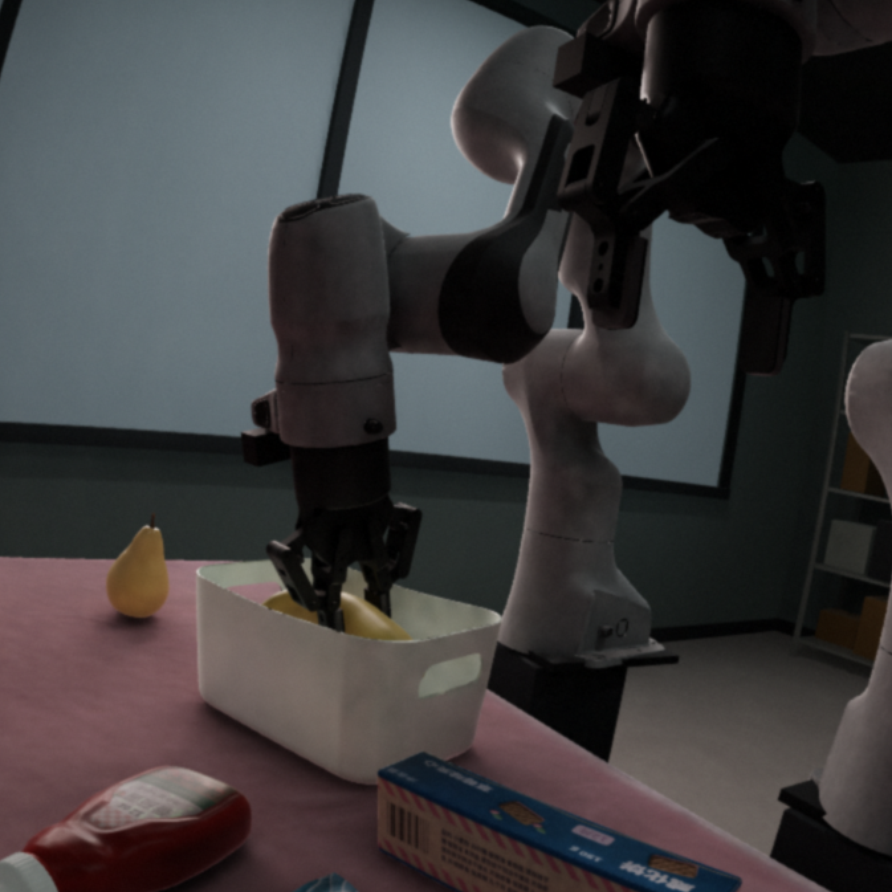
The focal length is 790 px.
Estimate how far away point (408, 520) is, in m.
0.641
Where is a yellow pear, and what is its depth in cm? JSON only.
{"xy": [141, 570], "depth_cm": 81.0}
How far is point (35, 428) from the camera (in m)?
2.099
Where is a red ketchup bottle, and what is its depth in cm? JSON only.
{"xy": [114, 826], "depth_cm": 35.9}
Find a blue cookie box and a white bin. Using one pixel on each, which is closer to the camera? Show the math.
Blue cookie box: at (591, 884), depth: about 36.9 cm
White bin: at (343, 700), depth: about 52.2 cm
Comparison: 36.9 < 52.2
Closer: blue cookie box
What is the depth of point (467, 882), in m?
0.417
